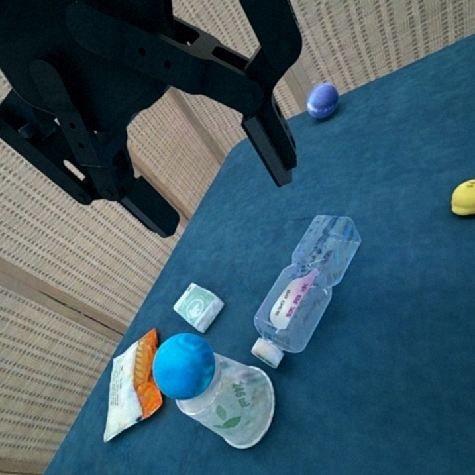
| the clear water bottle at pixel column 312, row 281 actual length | 16.0 cm |
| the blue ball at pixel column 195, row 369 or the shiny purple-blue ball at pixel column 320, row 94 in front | the blue ball |
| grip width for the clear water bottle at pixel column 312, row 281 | 5.5 cm |
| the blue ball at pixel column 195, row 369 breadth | 4.9 cm |
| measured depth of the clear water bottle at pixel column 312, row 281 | 25.9 cm |
